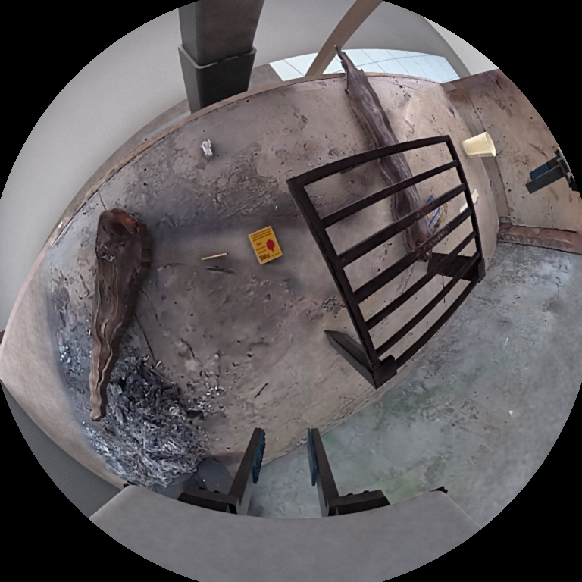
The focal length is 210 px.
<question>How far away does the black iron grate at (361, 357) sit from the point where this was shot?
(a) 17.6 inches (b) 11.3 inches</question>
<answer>b</answer>
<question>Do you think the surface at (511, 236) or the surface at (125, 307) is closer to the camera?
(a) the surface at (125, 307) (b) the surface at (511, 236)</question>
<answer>a</answer>
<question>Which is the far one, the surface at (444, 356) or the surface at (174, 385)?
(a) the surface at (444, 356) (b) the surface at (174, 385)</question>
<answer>a</answer>
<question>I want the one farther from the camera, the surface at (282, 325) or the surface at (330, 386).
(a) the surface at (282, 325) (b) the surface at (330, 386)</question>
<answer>b</answer>
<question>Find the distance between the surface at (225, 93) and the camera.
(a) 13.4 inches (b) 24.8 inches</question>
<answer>a</answer>
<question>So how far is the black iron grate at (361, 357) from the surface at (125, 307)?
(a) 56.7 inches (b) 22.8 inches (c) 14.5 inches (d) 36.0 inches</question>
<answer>c</answer>
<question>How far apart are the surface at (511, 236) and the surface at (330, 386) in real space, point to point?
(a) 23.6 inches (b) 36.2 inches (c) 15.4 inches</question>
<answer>b</answer>
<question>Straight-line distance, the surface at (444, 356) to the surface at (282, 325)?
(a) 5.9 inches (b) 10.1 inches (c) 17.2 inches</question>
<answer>c</answer>
